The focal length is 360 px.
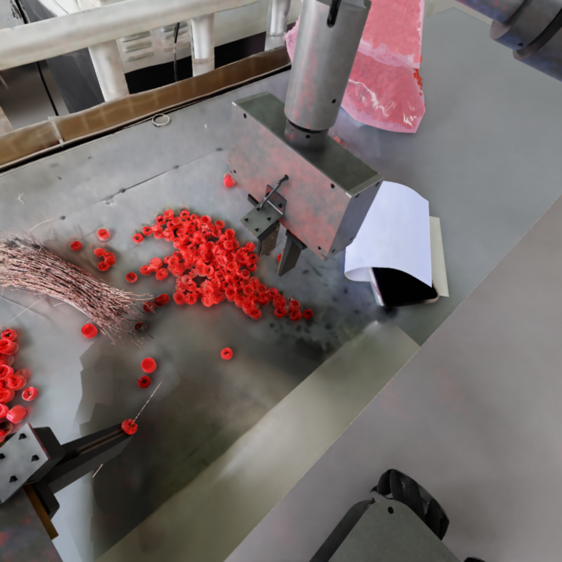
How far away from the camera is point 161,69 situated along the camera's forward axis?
37.91 inches

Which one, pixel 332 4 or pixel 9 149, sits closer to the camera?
pixel 332 4

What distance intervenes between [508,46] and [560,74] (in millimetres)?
41

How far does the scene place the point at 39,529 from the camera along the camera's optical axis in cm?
20.6

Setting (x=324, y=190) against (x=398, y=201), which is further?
(x=398, y=201)

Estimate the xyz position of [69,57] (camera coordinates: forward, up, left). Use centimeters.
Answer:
(111.4, 69.6, 66.0)

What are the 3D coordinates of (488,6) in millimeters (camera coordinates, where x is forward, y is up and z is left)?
(233, 179, -136)

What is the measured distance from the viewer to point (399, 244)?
0.48m

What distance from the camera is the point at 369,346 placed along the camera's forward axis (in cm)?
44.1

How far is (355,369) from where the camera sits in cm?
42.3

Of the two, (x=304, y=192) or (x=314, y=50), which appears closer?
(x=314, y=50)

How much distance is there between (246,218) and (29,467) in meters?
0.25

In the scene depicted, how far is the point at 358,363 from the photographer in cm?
42.7

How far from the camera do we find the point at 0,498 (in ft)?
0.67

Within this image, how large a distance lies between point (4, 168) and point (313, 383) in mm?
538

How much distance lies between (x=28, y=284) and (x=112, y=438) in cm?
22.8

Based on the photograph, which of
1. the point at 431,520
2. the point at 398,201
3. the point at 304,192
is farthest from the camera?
the point at 431,520

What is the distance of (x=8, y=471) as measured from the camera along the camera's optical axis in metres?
0.21

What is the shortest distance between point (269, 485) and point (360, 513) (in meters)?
0.64

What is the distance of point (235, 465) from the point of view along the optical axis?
0.35m

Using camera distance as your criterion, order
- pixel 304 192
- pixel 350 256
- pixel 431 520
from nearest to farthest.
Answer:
1. pixel 304 192
2. pixel 350 256
3. pixel 431 520

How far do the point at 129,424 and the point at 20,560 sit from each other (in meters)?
0.12

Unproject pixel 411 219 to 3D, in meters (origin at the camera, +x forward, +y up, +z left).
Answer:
(0.508, 0.088, -0.186)
